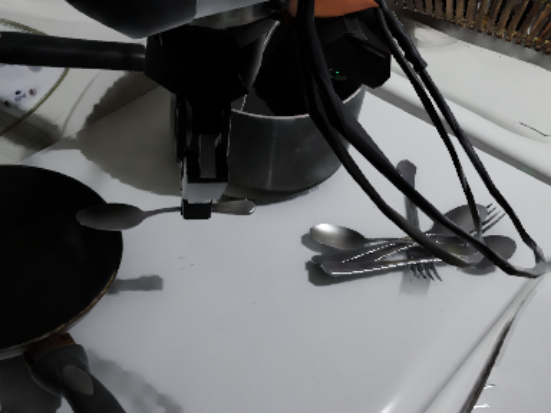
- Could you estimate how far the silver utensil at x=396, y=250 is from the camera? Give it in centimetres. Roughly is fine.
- 66 centimetres
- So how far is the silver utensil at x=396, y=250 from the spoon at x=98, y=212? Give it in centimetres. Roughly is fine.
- 26 centimetres
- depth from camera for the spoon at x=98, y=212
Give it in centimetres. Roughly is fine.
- 55 centimetres
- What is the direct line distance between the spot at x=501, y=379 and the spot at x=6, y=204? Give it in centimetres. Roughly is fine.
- 45 centimetres
